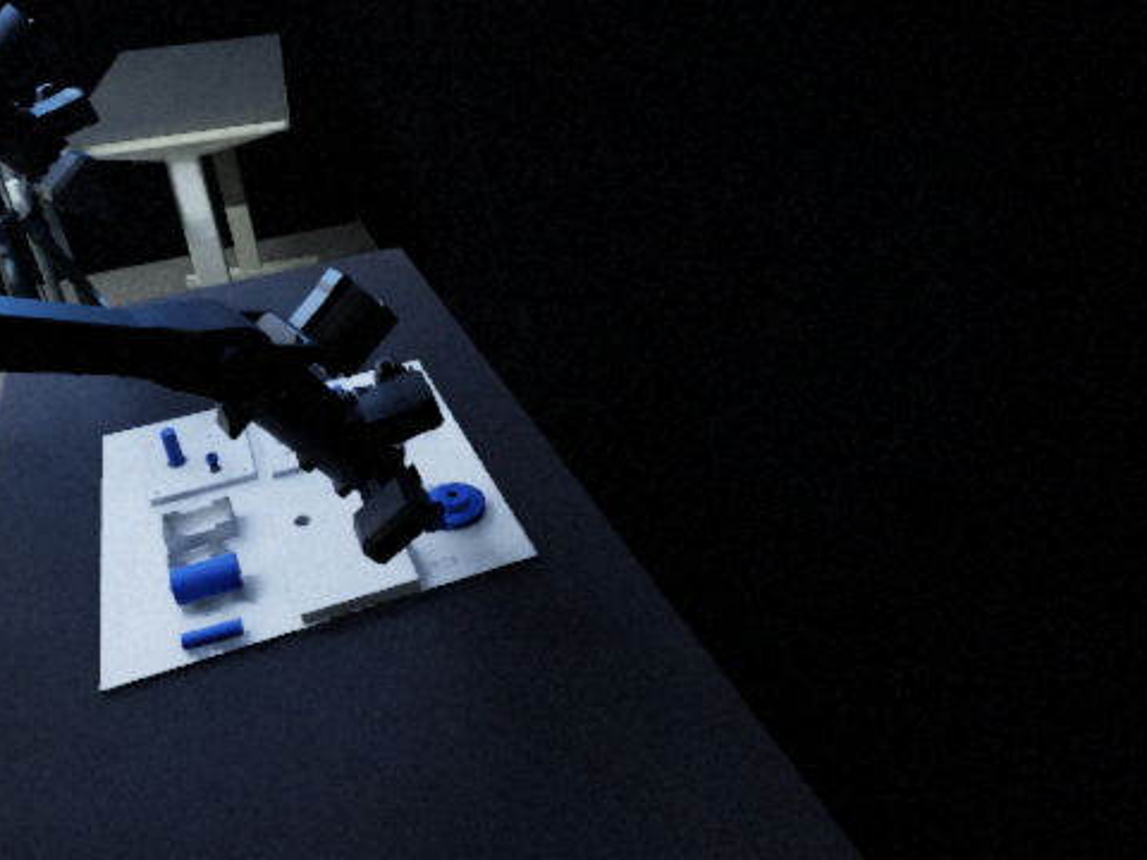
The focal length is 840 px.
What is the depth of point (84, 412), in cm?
102.9
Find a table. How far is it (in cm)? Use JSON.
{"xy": [170, 115], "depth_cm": 216.6}
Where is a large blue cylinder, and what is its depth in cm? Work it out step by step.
Location: (197, 588)
Endpoints: (169, 589), (240, 569)
Size in the image = sqrt((240 - 169)^2 + (589 - 569)^2) = 74 px
Actual size: about 6.1 cm
Depth = focal length * actual size / size in the image = 840 * 6.1 / 74 = 69.2 cm
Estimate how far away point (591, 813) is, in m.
0.57
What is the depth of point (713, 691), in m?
0.64
